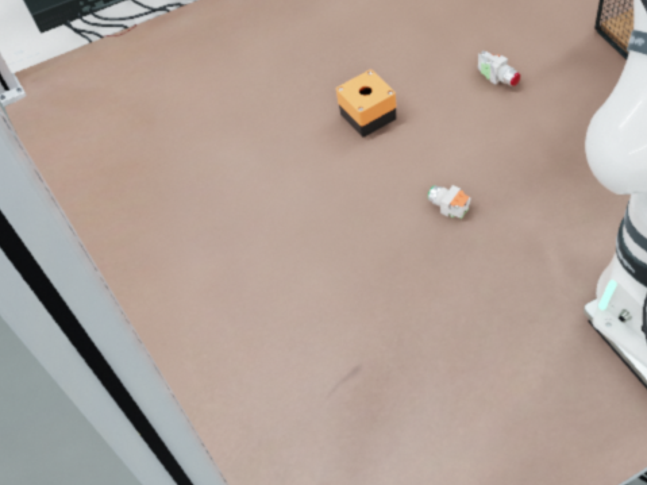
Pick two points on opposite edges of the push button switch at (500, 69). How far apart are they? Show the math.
Actual size ≈ 7.7 cm
Endpoints: (478, 64), (520, 75)
Size in the image = sqrt((520 - 478)^2 + (75 - 64)^2) = 43 px
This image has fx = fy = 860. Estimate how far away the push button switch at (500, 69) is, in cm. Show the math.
Depth = focal length * actual size / size in the image = 860 * 7.7 / 43 = 154.0 cm
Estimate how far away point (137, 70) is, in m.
1.573
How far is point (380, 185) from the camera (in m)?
1.396
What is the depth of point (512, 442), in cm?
114.7
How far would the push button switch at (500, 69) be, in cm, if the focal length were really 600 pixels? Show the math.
Depth = focal length * actual size / size in the image = 600 * 7.7 / 43 = 107.4 cm
